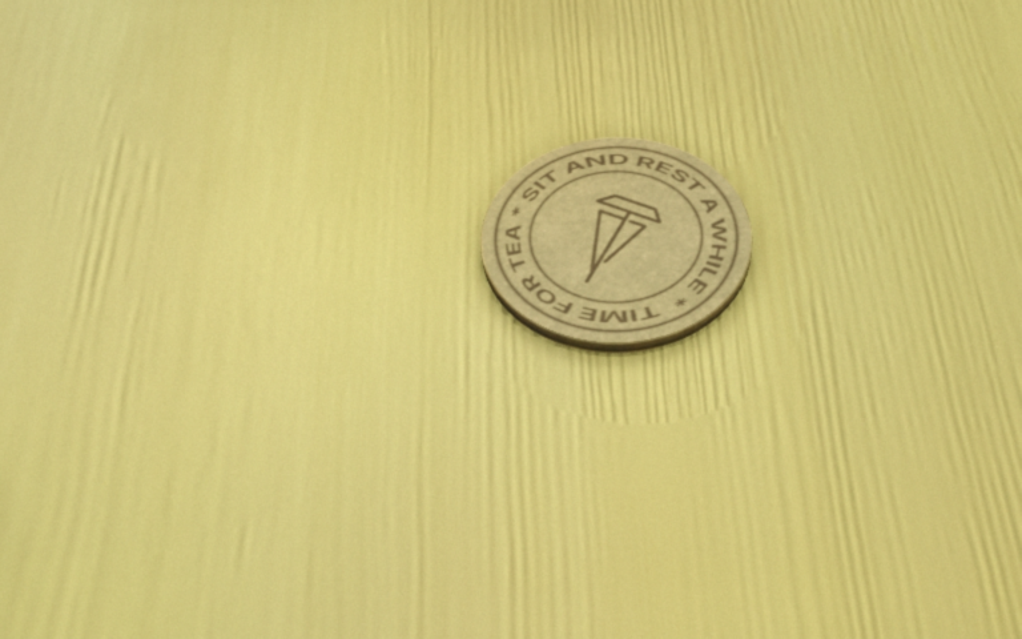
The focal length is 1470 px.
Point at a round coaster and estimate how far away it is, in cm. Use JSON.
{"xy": [643, 277], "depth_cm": 51.8}
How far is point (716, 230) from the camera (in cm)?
52.9
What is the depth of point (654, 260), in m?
0.522
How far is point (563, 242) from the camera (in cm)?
53.0
